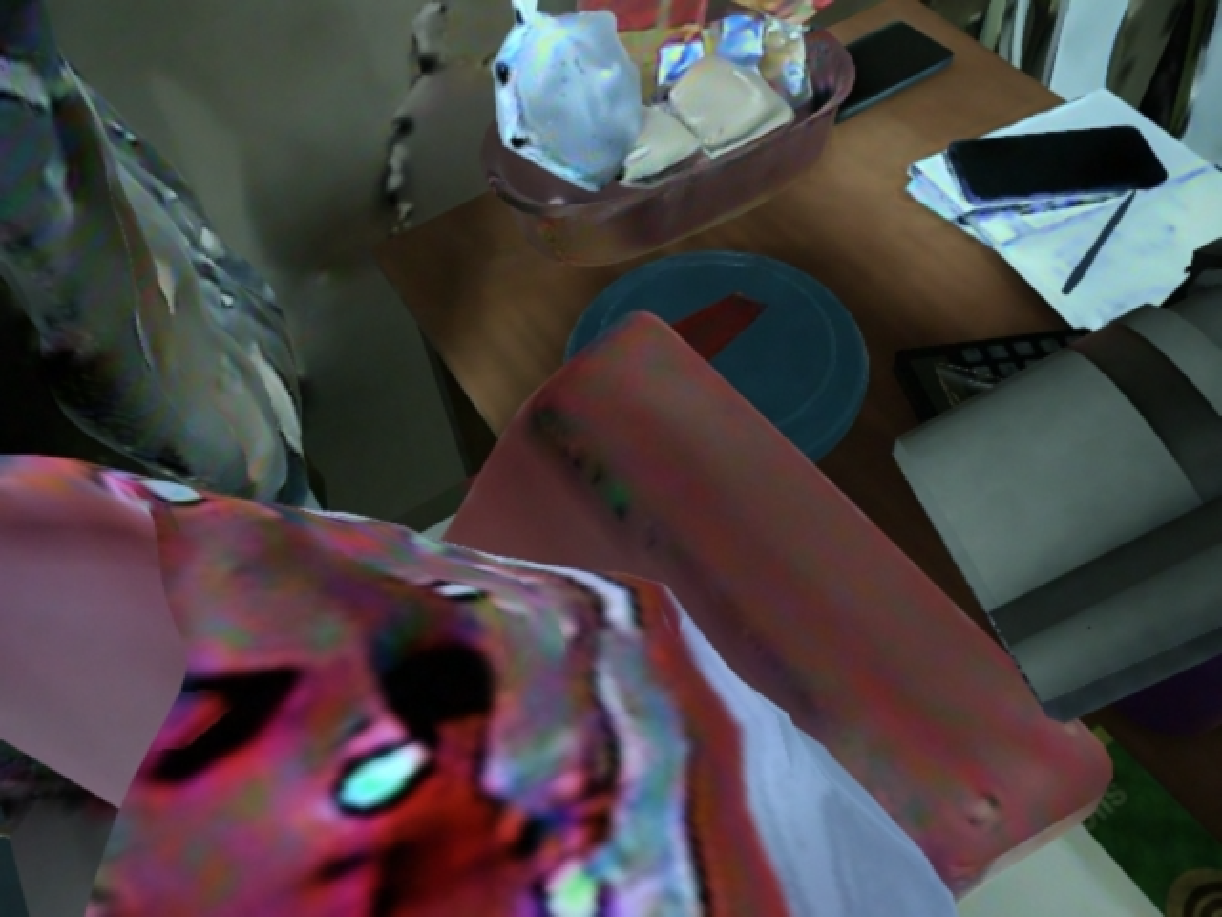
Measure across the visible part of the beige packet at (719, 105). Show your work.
True span ≈ 8.3 cm
Endpoints: (683, 69), (756, 141)
Span in the image = √((756 - 683)² + (141 - 69)²) = 103 px
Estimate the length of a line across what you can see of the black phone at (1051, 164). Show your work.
True span ≈ 16.4 cm
Endpoints: (954, 174), (1155, 154)
Span in the image = √((1155 - 954)² + (174 - 154)²) = 202 px
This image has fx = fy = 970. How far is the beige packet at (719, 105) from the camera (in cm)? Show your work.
Distance from the camera = focal length · true span / span in the image = 970 · 8.3 / 103 = 78.2 cm
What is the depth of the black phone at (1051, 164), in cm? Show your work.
Distance from the camera = focal length · true span / span in the image = 970 · 16.4 / 202 = 78.8 cm
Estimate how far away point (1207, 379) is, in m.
0.141
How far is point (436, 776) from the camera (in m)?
0.124
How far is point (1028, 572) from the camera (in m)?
0.144
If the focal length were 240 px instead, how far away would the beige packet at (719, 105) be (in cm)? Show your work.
Distance from the camera = focal length · true span / span in the image = 240 · 8.3 / 103 = 19.3 cm
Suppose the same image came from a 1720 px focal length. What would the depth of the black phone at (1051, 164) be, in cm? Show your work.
Distance from the camera = focal length · true span / span in the image = 1720 · 16.4 / 202 = 139.6 cm
